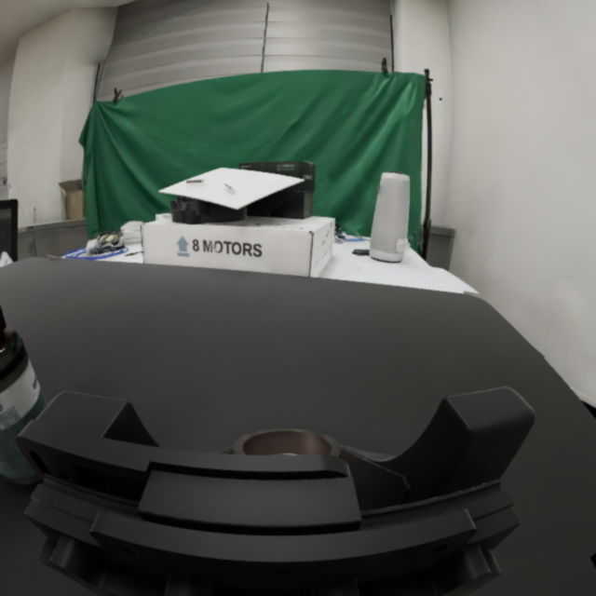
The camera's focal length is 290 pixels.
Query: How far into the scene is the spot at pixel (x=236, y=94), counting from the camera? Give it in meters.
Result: 1.214 meters
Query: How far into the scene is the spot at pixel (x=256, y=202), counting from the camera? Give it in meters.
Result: 0.758 meters
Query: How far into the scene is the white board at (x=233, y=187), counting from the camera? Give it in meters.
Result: 0.613 meters
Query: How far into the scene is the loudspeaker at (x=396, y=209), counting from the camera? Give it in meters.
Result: 0.773 meters
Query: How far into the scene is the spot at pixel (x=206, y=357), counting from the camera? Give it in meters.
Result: 0.285 meters
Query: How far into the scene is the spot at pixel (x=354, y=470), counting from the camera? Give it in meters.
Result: 0.105 meters
